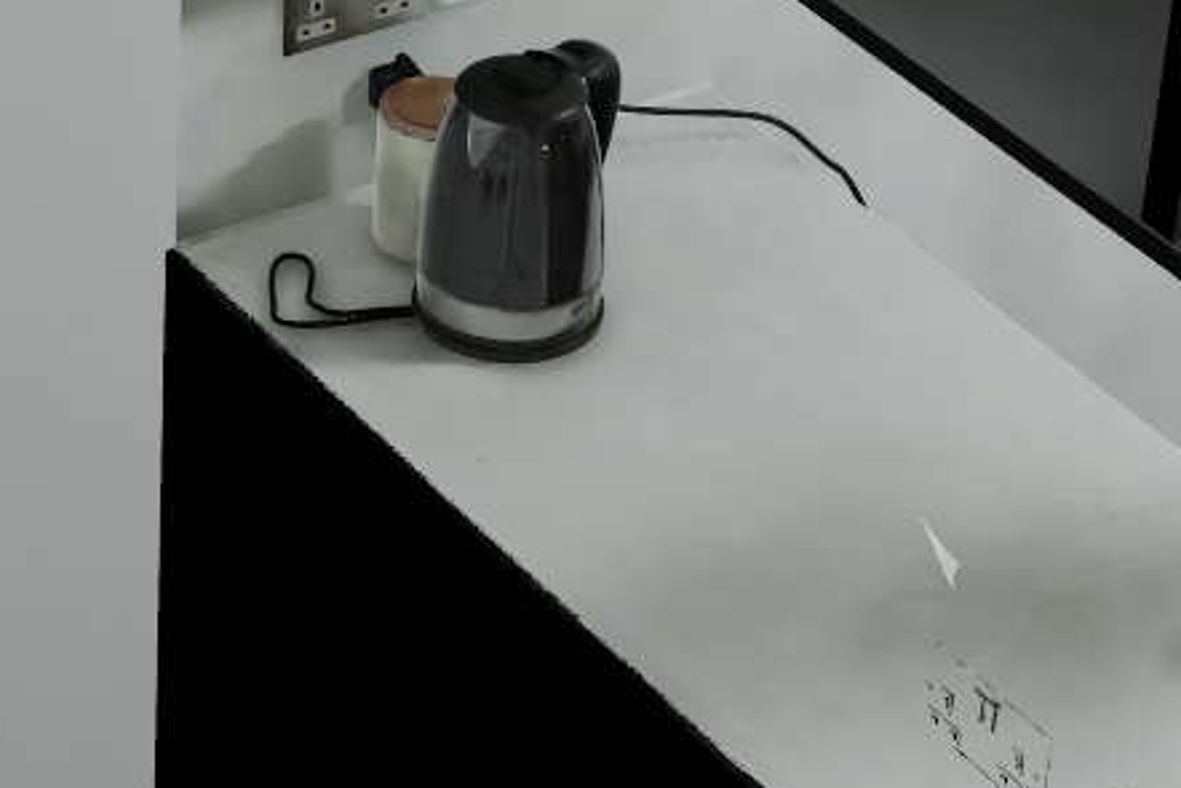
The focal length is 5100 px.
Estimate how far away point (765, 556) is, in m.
4.12
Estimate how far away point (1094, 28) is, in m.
3.50
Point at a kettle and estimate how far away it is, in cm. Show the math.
Pixel: (543, 215)
Edges: (504, 339), (529, 50)
Size in pixels = √((529 − 504)² + (339 − 50)²) = 290 px
Physical size ≈ 24.5 cm
Distance = focal length × physical size ÷ size in pixels = 5100 × 24.5 ÷ 290 = 430.9 cm
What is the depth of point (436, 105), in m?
4.42
